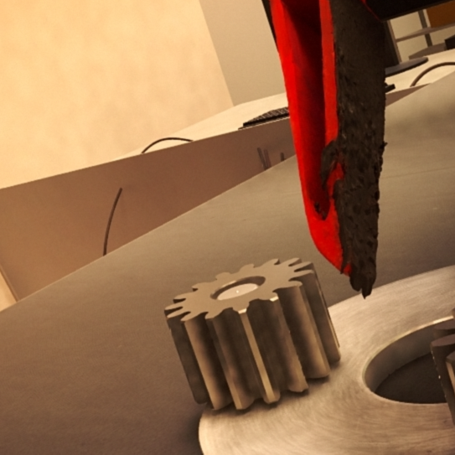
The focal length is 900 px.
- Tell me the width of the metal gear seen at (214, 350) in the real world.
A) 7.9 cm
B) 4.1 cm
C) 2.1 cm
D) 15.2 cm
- B)
